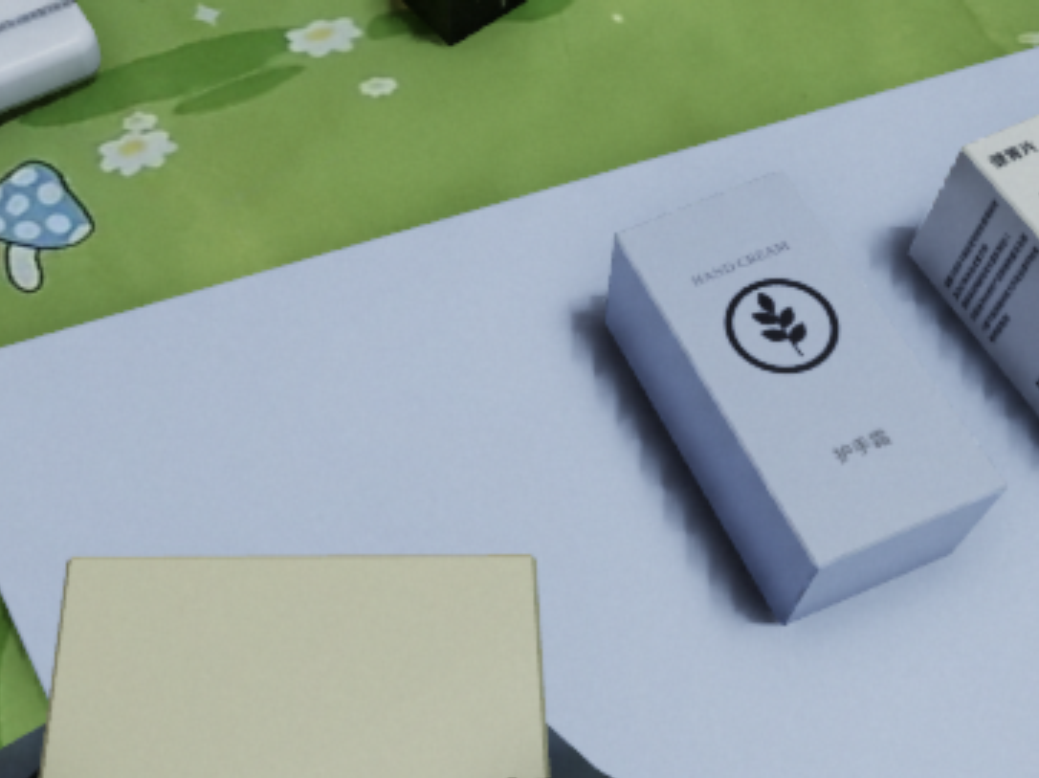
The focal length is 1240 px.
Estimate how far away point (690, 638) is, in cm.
25.5
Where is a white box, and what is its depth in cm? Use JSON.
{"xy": [741, 314], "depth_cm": 24.9}
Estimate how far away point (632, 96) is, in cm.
33.8
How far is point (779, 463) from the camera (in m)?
0.23
